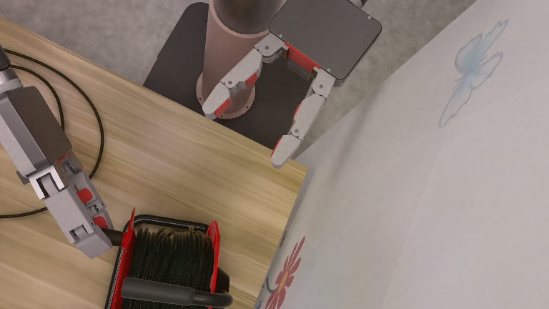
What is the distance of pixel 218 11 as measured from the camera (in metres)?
1.038

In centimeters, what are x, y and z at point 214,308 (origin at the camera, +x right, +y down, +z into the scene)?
(-10.0, 25.9, 85.1)

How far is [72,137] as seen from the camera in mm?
1050

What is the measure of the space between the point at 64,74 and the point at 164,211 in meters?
0.362

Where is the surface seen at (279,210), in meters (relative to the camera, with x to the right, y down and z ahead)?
(0.010, 0.121, 1.094)

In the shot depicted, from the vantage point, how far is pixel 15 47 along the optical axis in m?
1.066

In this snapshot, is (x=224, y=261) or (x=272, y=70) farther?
(x=272, y=70)

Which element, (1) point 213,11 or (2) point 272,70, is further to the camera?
(2) point 272,70

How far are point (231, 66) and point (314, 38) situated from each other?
48.7 centimetres

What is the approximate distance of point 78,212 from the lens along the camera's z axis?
2.310 ft

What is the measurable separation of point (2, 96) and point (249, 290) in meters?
0.614

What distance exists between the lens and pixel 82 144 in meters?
1.051

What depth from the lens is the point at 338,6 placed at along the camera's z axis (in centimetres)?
77.1

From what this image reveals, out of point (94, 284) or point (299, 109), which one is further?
point (94, 284)

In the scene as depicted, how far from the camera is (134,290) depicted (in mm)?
697

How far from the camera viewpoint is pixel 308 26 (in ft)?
2.509

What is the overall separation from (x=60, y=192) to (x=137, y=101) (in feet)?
1.404
